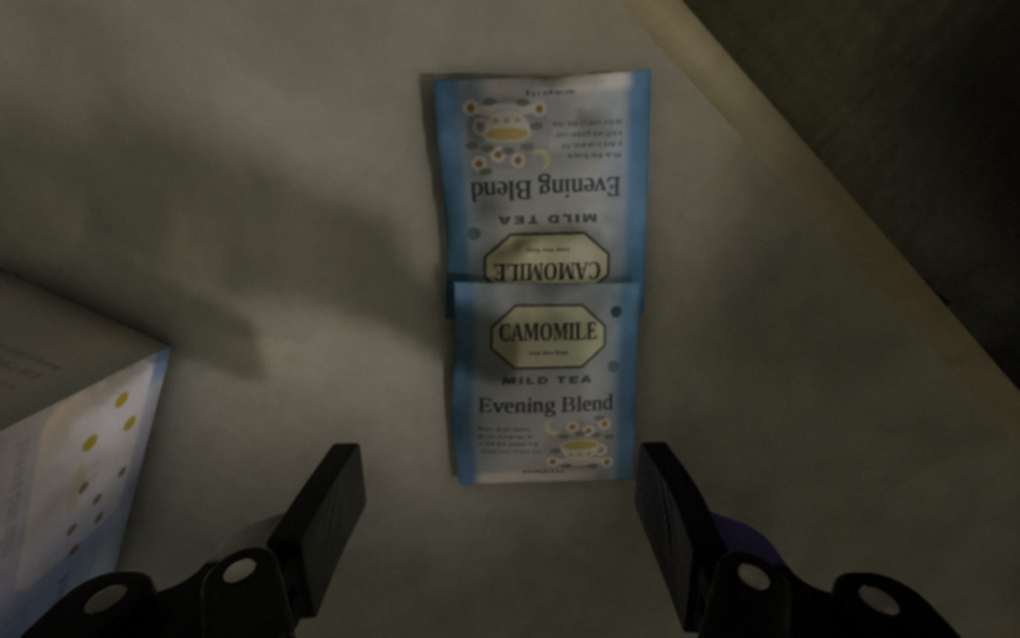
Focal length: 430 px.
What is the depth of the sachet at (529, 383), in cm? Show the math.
Actual span ≈ 6.7 cm
Edges: (453, 383), (636, 383)
Span in the image = 636 − 453 = 183 px
Depth = focal length × actual span ÷ span in the image = 430 × 6.7 ÷ 183 = 15.7 cm
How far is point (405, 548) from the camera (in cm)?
18.1
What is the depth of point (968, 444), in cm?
17.4
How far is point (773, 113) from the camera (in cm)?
13.7
